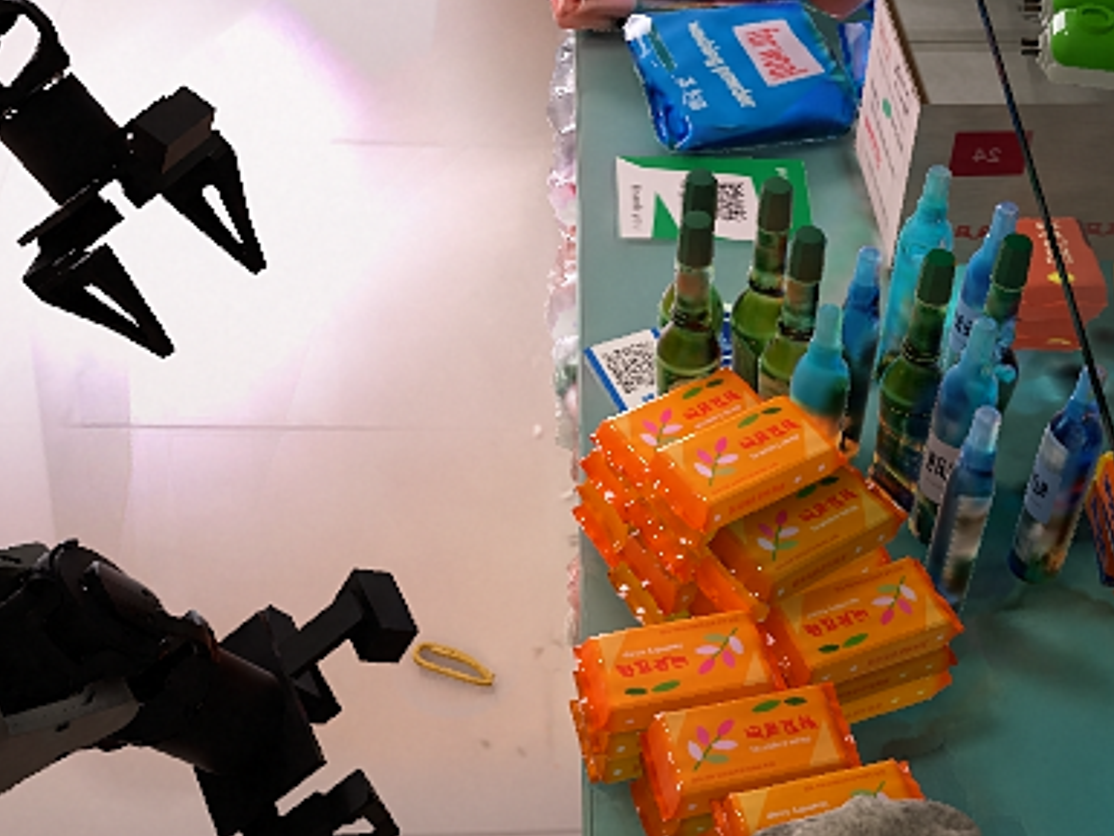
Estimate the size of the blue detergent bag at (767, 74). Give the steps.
Real size ≈ 20.1 cm
Edge pixels: (642, 85), (844, 68)
Apparent size = √((844 − 642)² + (85 − 68)²) = 203 px
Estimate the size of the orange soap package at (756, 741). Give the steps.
Real size ≈ 13.0 cm
Edge pixels: (648, 773), (844, 717)
Apparent size = √((844 − 648)² + (773 − 717)²) = 204 px
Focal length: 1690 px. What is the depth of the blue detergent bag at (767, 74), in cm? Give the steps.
Distance = focal length × real size ÷ apparent size = 1690 × 20.1 ÷ 203 = 167.3 cm
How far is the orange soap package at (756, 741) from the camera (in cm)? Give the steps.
Distance = focal length × real size ÷ apparent size = 1690 × 13.0 ÷ 204 = 107.7 cm
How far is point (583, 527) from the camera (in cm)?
125.2
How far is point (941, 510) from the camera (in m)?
1.156
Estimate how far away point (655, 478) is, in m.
1.137
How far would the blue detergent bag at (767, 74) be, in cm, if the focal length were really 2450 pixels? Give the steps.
Distance = focal length × real size ÷ apparent size = 2450 × 20.1 ÷ 203 = 242.6 cm
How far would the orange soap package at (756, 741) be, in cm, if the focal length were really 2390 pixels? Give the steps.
Distance = focal length × real size ÷ apparent size = 2390 × 13.0 ÷ 204 = 152.3 cm
